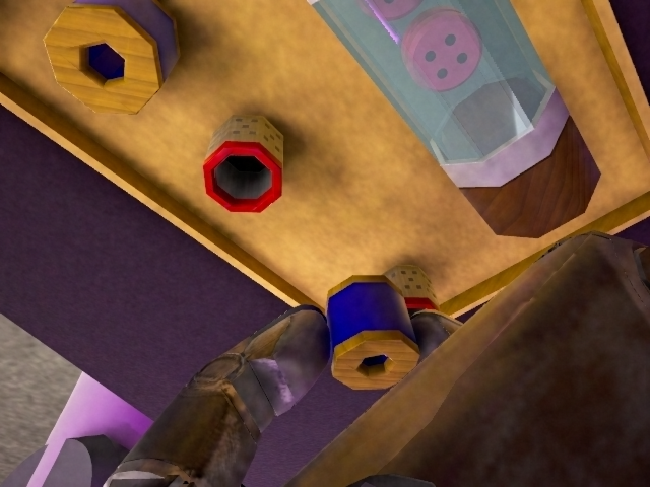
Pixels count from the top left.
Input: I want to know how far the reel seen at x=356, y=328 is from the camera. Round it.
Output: About 11cm
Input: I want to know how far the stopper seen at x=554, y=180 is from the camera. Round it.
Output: About 10cm
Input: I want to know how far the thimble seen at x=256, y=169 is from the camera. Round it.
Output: About 13cm
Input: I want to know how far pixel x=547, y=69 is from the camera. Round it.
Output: About 12cm
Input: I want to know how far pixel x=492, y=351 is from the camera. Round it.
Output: About 2cm
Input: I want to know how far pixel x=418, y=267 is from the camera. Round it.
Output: About 16cm
